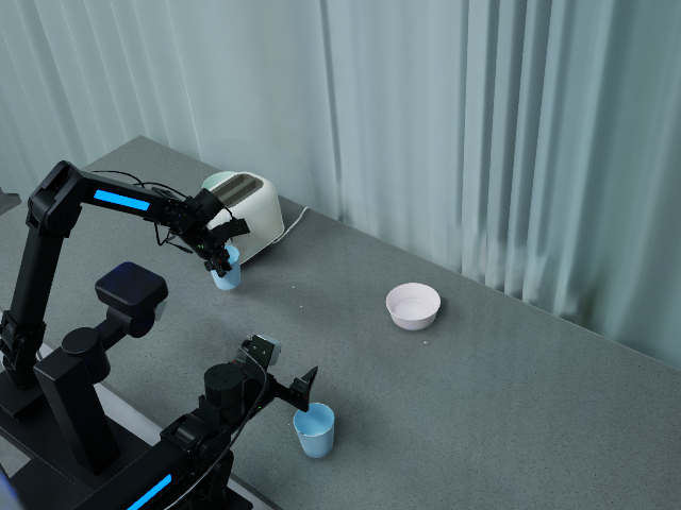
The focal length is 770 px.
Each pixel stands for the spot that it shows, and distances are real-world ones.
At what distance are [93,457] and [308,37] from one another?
1.04 m

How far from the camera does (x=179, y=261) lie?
1.99m

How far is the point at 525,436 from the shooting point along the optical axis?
1.50m

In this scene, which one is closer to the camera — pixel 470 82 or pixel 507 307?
pixel 470 82

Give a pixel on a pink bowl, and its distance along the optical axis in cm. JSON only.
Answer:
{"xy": [422, 306], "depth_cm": 178.7}

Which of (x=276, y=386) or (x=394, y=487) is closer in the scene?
(x=276, y=386)

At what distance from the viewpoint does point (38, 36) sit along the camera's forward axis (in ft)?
8.75

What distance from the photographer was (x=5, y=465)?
8.243ft

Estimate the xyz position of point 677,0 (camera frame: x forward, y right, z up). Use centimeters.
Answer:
(126.1, 55.3, 41.8)

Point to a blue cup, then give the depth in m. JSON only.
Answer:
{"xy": [317, 431], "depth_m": 1.530}

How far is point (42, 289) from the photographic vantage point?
4.729 feet

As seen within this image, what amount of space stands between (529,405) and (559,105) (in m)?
0.60

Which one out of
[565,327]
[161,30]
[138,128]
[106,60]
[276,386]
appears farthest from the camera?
[138,128]

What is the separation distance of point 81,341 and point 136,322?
0.316 feet

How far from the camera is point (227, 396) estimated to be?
3.866 ft

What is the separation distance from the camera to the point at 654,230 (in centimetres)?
148.7

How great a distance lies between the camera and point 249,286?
1894mm

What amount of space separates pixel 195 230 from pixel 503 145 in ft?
2.20

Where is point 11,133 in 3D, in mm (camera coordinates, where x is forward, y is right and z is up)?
(3263, -1398, 517)
